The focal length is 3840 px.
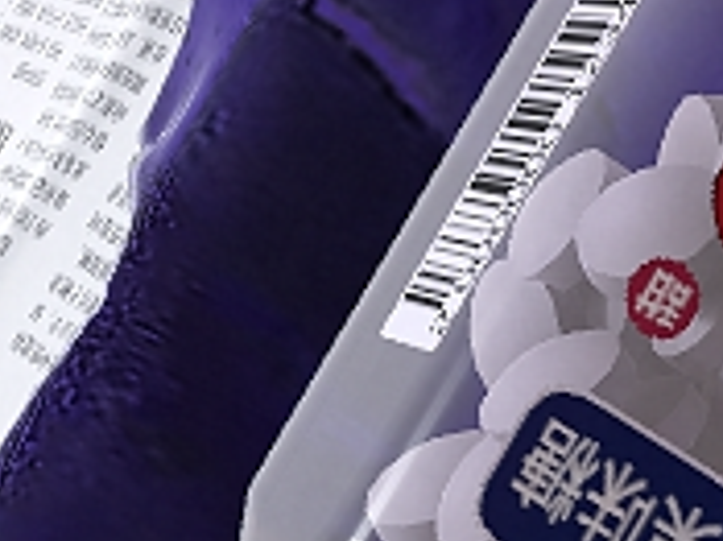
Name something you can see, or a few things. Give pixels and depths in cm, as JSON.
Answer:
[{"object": "clear candy bottle", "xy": [720, 340], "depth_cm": 26.8}]

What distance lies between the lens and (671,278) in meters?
0.266

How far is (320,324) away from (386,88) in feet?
0.071

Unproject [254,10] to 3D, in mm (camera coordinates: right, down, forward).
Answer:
(-10, -23, 341)

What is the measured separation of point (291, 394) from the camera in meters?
0.331

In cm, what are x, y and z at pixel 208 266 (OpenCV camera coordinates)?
(-1.3, 0.0, 33.2)

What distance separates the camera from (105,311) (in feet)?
1.090

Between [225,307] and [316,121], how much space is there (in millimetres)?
18

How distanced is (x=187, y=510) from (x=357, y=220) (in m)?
0.029

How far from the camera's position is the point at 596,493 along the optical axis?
26.6 cm

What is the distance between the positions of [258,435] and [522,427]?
2.75 inches

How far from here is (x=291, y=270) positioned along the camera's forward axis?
0.333 m

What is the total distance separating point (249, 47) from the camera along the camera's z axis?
0.338 meters

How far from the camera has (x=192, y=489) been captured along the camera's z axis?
329 mm

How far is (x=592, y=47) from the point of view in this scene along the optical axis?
0.274 m
